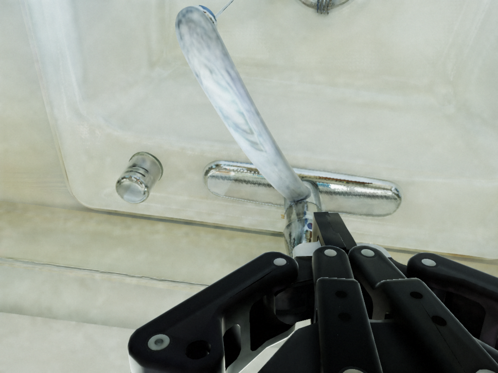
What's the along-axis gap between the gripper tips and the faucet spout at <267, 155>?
13.5 cm
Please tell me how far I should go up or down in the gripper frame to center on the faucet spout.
Up: 0.4 cm
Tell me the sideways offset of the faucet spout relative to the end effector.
Left: 2.3 cm
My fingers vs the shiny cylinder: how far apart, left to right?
Left: 16.7 cm
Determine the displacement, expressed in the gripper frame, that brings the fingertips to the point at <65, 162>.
Left: 28.0 cm; down: 4.4 cm; forward: 28.6 cm
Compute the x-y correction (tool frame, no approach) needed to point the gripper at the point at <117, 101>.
Left: 21.5 cm; up: 3.1 cm
